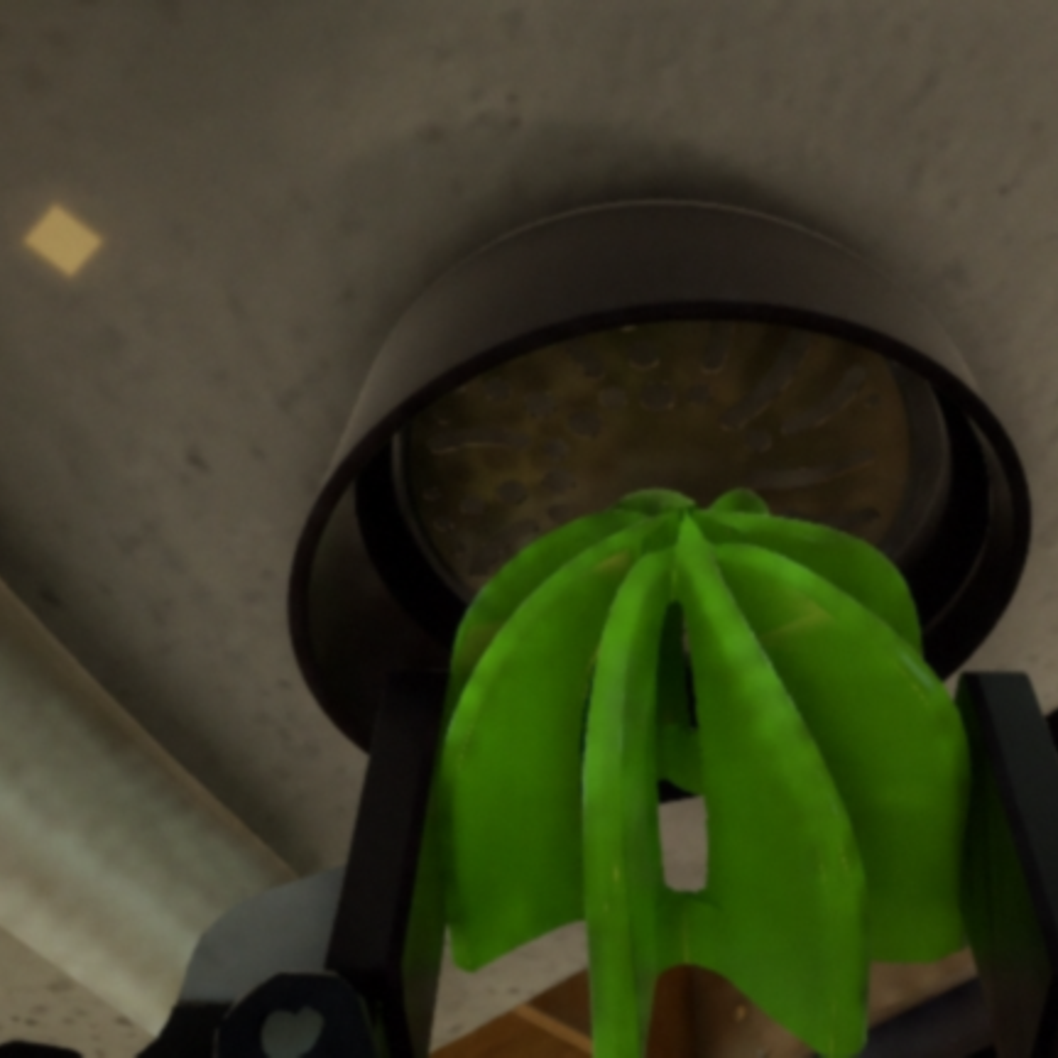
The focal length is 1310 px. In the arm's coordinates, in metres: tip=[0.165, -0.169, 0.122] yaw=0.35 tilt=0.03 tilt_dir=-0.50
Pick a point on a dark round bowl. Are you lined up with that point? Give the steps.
Dark round bowl: pixel (686, 263)
Going straight down, the gripper lands at: (682, 478)
Offset right in the picture ≈ -0.003 m
Offset up in the picture ≈ 0.042 m
Picture right, in the arm's axes = (cos(yaw), sin(yaw)) = (cos(0.35), sin(0.35)) = (0.939, 0.343)
Picture up, in the arm's axes = (-sin(yaw), cos(yaw)) = (-0.343, 0.939)
Move = offset right · picture right + offset up · picture up = -0.003 · (0.939, 0.343) + 0.042 · (-0.343, 0.939) = (-0.017, 0.038) m
Target = tip + move = (0.165, -0.169) + (-0.017, 0.038) = (0.148, -0.131) m
Distance to move = √((-0.017)² + 0.038²) = 0.042 m
Lined up (within 0.02 m)? 0.042 ≥ 0.02, so no
